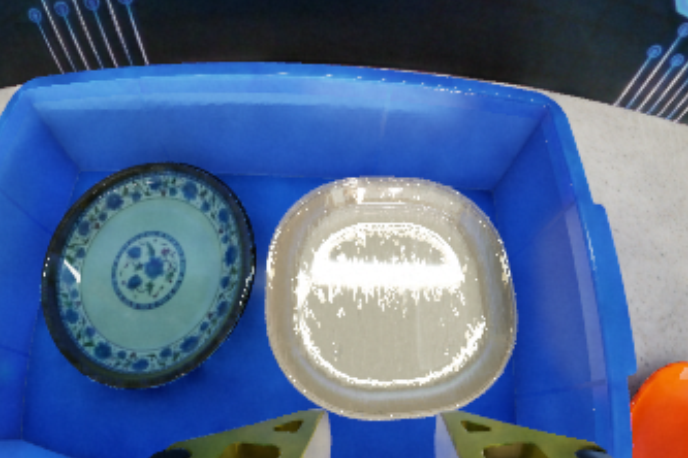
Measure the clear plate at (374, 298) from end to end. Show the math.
Physical span ≈ 14.3 cm
Edges: (266, 298), (513, 298)
Apparent span = 513 − 266 = 247 px
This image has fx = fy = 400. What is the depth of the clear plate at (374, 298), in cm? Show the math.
Distance from the camera = focal length × physical span ÷ apparent span = 400 × 14.3 ÷ 247 = 23.2 cm
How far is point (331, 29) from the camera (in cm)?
30.9
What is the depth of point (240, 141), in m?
0.241
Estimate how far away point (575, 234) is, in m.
0.185
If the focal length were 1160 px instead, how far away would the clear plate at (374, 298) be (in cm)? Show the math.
Distance from the camera = focal length × physical span ÷ apparent span = 1160 × 14.3 ÷ 247 = 67.2 cm
